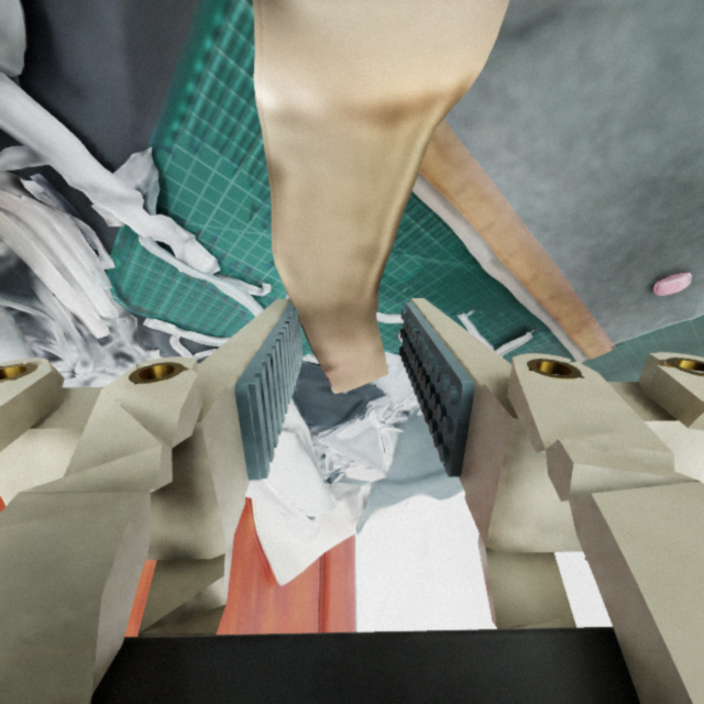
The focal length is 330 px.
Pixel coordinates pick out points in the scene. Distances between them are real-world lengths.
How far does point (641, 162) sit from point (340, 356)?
0.196 meters

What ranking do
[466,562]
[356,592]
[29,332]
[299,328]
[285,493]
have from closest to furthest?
[299,328] → [29,332] → [285,493] → [356,592] → [466,562]

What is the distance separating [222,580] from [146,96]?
198mm

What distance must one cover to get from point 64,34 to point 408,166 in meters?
0.172

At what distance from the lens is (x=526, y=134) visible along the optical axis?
0.537 feet

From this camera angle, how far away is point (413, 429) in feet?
1.457

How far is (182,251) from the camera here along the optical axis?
21.8cm

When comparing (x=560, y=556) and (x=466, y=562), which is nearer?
(x=560, y=556)

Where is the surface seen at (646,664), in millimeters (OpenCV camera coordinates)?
(14, 15, 16)

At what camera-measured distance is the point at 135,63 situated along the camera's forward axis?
141 millimetres

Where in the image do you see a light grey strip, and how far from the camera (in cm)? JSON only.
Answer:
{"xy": [118, 198], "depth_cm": 18.5}

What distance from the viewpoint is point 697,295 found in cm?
27.1

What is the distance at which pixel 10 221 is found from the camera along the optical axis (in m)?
0.189

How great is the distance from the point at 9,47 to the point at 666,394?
228 millimetres

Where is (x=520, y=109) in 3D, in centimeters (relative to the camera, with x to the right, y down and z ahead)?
(7.9, -11.4, 15.4)

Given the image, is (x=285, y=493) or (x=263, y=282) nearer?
(x=263, y=282)

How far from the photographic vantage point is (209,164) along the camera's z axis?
17.6cm

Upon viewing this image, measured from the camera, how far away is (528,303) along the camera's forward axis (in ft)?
0.884
